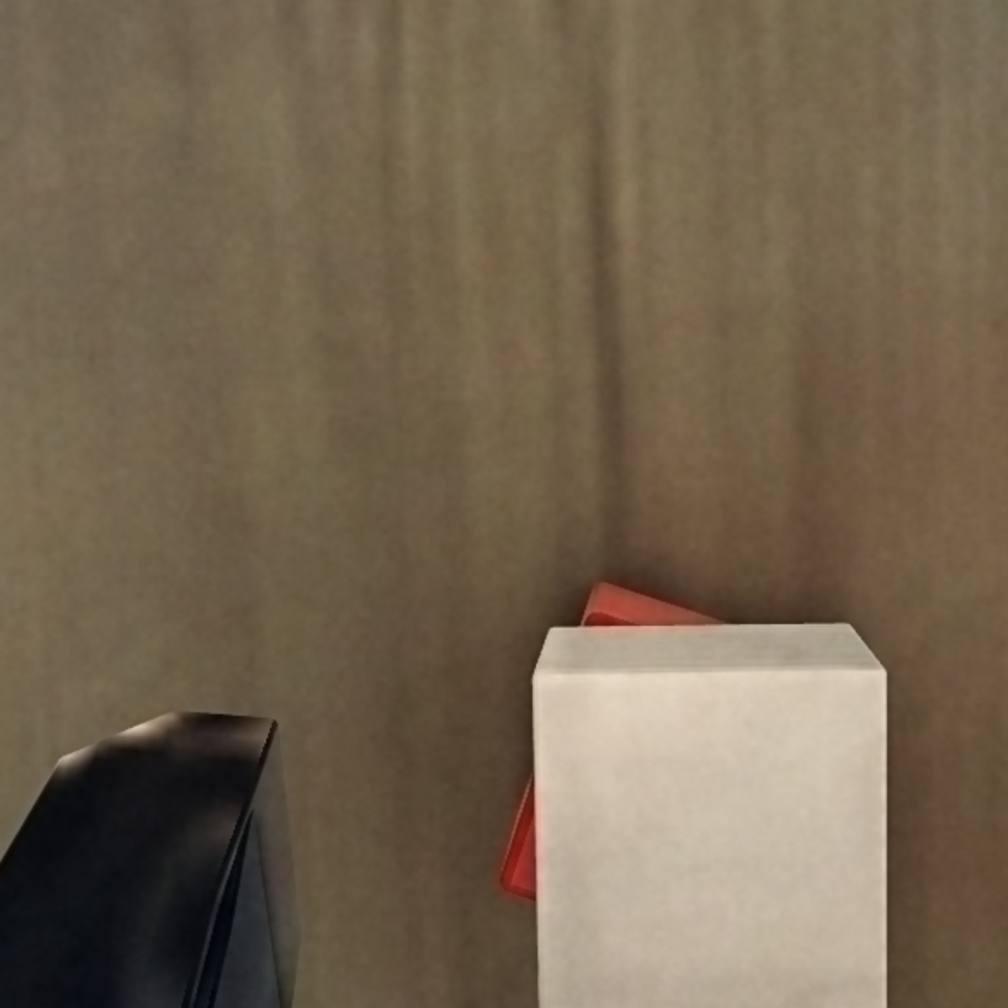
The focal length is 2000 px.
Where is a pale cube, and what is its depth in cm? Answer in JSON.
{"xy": [704, 837], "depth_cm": 16.2}
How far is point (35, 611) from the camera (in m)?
0.217
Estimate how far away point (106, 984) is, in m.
0.106
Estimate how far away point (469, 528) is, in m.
0.216
